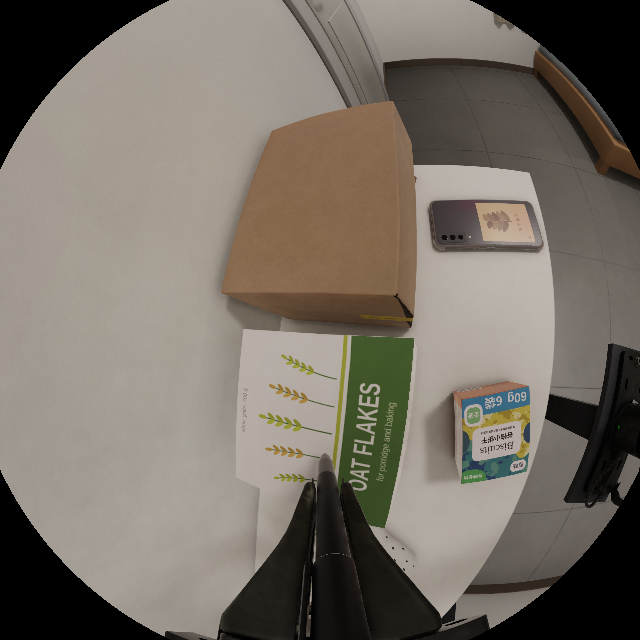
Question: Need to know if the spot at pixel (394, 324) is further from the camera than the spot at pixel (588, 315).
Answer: No.

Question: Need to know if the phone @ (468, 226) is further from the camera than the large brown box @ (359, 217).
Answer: Yes.

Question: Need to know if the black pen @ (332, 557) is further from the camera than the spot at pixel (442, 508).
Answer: No.

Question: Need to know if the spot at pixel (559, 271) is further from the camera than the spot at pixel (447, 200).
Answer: Yes.

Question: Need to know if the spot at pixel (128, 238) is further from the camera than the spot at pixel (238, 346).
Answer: No.

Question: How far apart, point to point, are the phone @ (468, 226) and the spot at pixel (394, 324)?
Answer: 0.174 meters.

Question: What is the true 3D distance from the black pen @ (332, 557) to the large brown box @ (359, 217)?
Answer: 0.214 meters.

